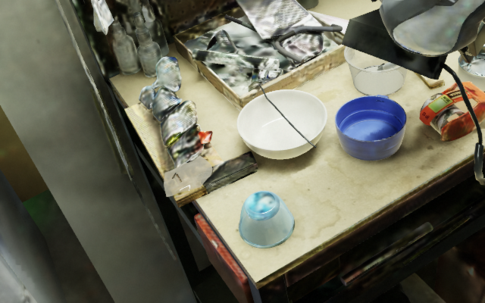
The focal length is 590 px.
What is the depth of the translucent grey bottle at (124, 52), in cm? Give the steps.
Actual size ~ 7.4 cm
Edge pixels: (121, 40), (132, 74)
Apparent size = sqrt((132 - 121)**2 + (74 - 40)**2) = 36 px
Depth = focal length * actual size / apparent size = 590 * 7.4 / 36 = 121.3 cm
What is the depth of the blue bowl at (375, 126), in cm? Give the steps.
Actual size ~ 10.2 cm
Edge pixels: (335, 127), (405, 127)
Apparent size = 405 - 335 = 70 px
Depth = focal length * actual size / apparent size = 590 * 10.2 / 70 = 86.0 cm
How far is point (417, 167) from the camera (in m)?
0.872
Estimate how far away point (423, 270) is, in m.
1.583
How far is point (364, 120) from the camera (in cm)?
96.0
